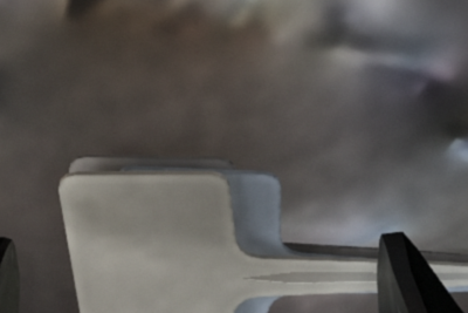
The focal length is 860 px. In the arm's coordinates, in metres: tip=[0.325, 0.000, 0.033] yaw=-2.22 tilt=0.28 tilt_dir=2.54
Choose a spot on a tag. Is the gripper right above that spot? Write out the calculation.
Tag: at (133, 240)
Going straight down, the gripper lands at: (202, 246)
Gap right in the picture: about -0.015 m
Gap up in the picture: about 0.003 m
Picture right, in the arm's axes = (cos(yaw), sin(yaw)) = (cos(-2.22), sin(-2.22)) = (-0.605, -0.797)
Picture up, in the arm's axes = (-sin(yaw), cos(yaw)) = (0.797, -0.605)
Move = gap right * picture right + gap up * picture up = -0.015 * (-0.605, -0.797) + 0.003 * (0.797, -0.605) = (0.011, 0.010) m
Goal = tip + move = (0.325, 0.000) + (0.011, 0.010) = (0.336, 0.010) m
Length of the move = sqrt(0.011^2 + 0.010^2) = 0.015 m
Lined up (within 0.02 m)? 0.015 < 0.02, so yes
